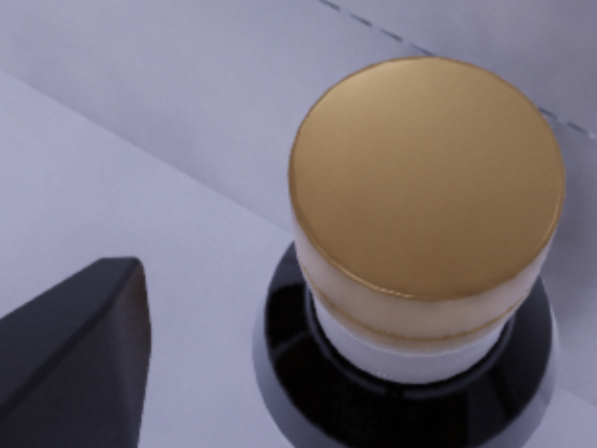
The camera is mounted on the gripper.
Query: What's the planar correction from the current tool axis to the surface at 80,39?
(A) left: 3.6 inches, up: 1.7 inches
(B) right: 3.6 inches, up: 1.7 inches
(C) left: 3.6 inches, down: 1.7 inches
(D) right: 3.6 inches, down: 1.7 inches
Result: C
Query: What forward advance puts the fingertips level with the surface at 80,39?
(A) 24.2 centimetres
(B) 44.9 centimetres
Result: A
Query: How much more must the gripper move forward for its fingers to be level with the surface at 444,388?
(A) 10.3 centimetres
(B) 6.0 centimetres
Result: B
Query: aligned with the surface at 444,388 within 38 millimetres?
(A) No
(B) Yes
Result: A
